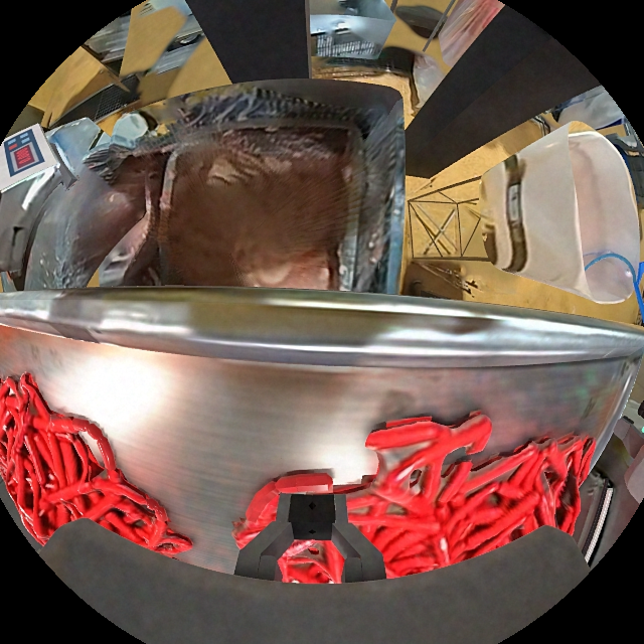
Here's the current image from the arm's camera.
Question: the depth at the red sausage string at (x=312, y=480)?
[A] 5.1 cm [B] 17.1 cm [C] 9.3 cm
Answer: [B]

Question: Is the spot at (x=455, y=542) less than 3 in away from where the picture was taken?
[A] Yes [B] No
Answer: [B]

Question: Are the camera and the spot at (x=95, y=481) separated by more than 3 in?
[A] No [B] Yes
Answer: [B]

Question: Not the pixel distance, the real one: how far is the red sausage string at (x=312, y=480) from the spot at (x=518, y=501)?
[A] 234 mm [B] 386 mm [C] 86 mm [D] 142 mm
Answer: [A]

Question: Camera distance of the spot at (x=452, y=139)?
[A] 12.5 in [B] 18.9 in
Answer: [B]

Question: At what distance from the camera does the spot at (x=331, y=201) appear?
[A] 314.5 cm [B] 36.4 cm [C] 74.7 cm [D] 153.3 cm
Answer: [B]

